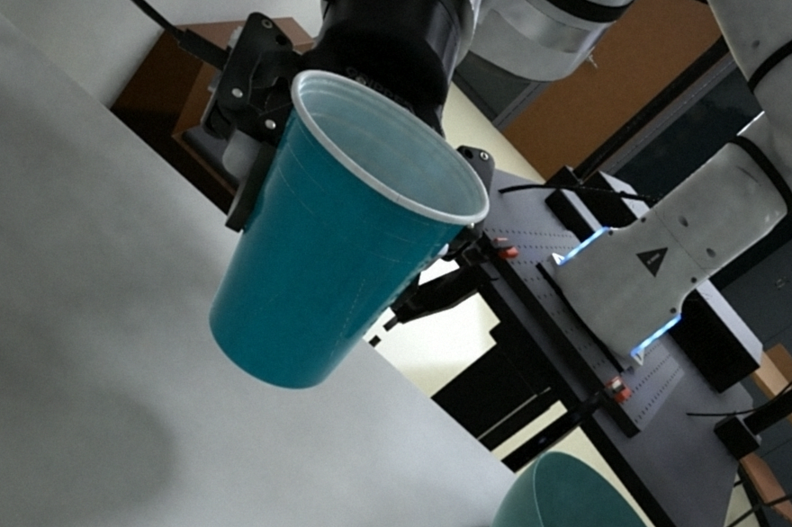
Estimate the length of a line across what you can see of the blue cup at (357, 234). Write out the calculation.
Actual span ≈ 13.6 cm
Opposite edges: (301, 389), (404, 108)
Span in the image = √((404 − 301)² + (389 − 108)²) = 299 px
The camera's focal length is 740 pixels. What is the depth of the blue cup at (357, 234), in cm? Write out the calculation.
Depth = focal length × actual span ÷ span in the image = 740 × 13.6 ÷ 299 = 33.7 cm
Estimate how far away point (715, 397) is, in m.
1.375
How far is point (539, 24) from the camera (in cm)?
45.4
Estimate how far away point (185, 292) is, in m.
0.438
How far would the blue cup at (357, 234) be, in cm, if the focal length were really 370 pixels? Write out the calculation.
Depth = focal length × actual span ÷ span in the image = 370 × 13.6 ÷ 299 = 16.8 cm
